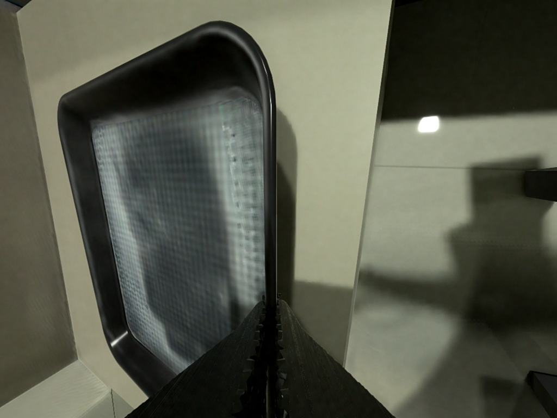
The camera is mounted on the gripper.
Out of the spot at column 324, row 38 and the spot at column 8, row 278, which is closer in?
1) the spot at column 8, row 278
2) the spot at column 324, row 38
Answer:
2
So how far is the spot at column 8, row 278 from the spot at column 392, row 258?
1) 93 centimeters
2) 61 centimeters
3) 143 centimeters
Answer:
2
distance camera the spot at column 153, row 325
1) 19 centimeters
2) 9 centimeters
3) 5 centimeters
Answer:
1
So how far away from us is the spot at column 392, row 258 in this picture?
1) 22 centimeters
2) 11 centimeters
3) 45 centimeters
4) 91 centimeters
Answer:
3
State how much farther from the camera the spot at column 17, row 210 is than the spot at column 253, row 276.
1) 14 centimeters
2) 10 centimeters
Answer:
1
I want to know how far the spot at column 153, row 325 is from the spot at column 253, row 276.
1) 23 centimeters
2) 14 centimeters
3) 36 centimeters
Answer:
2
